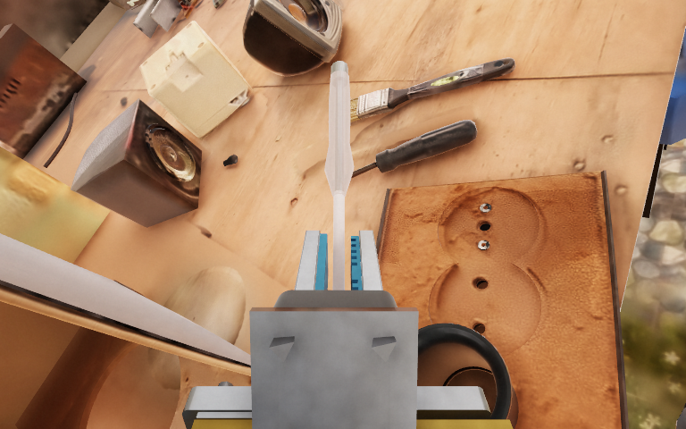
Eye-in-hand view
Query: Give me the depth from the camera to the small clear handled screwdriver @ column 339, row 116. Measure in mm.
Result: 196
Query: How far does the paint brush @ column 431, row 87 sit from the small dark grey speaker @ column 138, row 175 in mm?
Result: 306
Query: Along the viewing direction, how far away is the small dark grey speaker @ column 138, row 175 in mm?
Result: 423
